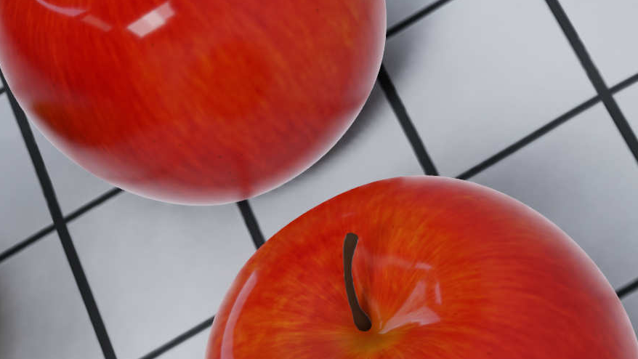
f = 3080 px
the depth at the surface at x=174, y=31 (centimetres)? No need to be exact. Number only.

61

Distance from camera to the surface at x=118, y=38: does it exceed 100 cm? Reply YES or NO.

NO

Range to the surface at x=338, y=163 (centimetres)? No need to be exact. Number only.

66

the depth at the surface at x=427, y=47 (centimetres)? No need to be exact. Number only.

67

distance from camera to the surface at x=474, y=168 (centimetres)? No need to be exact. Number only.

65

